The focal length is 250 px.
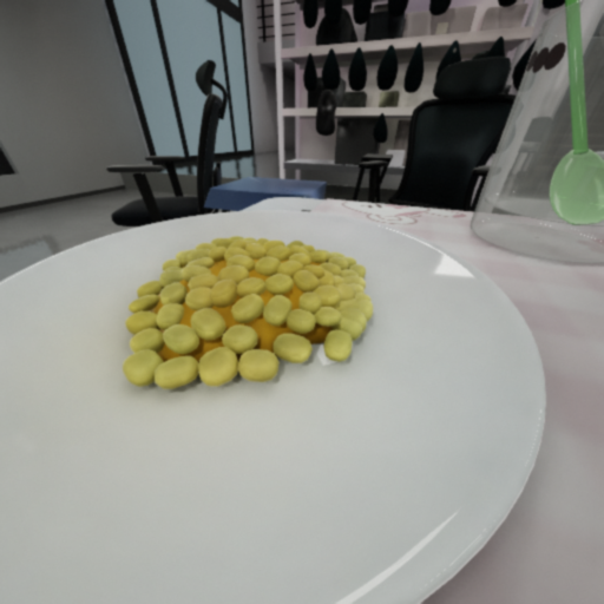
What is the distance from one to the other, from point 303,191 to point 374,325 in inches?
51.12

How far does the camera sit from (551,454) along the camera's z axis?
0.168 ft

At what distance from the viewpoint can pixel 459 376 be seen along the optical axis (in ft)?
0.174

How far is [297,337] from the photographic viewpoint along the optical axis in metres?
0.063

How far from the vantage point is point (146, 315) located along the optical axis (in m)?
0.069

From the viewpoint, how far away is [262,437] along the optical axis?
4.6 cm

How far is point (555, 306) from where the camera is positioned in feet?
0.315

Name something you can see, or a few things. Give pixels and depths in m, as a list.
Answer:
- office chair (130,212): 1.361 m

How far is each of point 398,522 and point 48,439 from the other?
5.8 cm

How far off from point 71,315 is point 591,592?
124 mm

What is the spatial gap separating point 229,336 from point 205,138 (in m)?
1.483

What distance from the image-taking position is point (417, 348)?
0.211 ft

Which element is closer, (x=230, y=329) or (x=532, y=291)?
(x=230, y=329)

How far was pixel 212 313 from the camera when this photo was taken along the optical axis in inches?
2.50

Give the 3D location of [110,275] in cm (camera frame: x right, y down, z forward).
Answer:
(-7.3, -1.0, 9.4)

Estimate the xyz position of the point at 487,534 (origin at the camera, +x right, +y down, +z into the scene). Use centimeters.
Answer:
(2.2, 2.8, 2.9)

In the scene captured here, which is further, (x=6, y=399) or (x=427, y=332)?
(x=427, y=332)

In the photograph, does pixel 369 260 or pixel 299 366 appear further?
pixel 369 260
